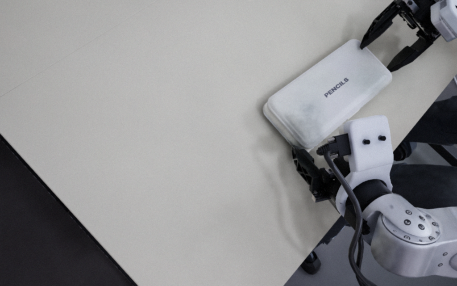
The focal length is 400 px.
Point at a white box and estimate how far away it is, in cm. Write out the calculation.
Location: (305, 98)
Endpoints: (307, 69), (348, 119)
Size in pixels = sqrt((348 - 307)^2 + (119 - 69)^2) = 65 px
Real size ≈ 8.9 cm
Depth = focal length * real size / size in pixels = 400 * 8.9 / 65 = 54.8 cm
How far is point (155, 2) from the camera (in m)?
0.58
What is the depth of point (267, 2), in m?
0.63
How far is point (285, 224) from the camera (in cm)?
49.6
